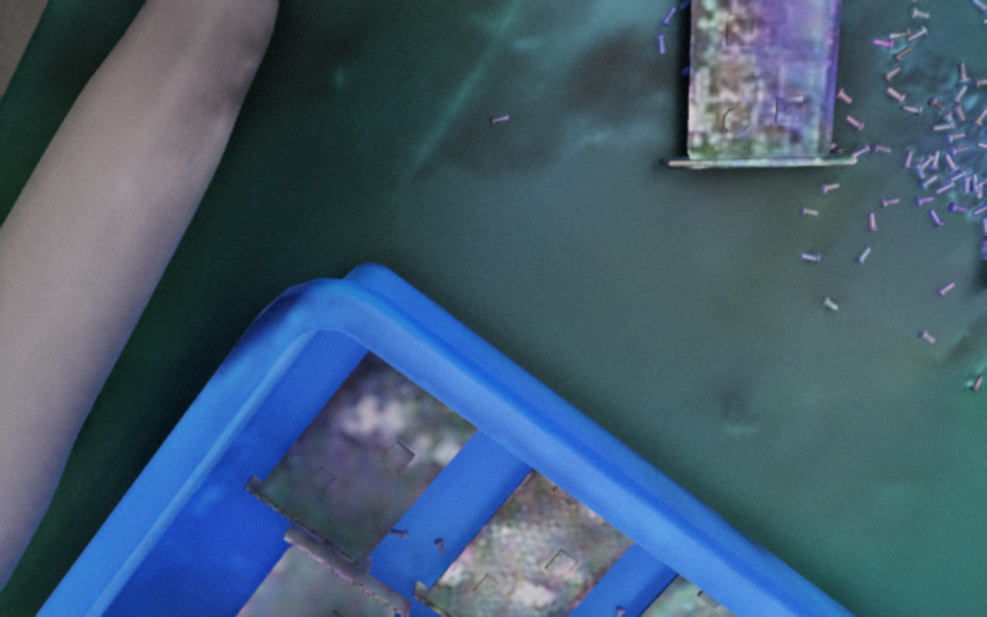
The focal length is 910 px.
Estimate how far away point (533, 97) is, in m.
0.224
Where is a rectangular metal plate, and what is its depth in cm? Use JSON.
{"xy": [354, 487], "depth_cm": 23.8}
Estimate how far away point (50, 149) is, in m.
0.201
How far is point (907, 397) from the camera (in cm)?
24.4
